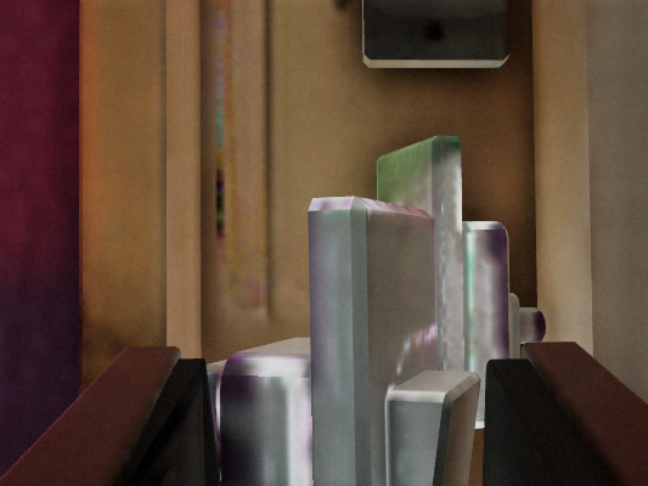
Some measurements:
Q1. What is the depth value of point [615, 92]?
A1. ~113mm

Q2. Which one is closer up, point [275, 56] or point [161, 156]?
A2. point [161, 156]

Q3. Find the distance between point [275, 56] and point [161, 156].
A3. ~39mm

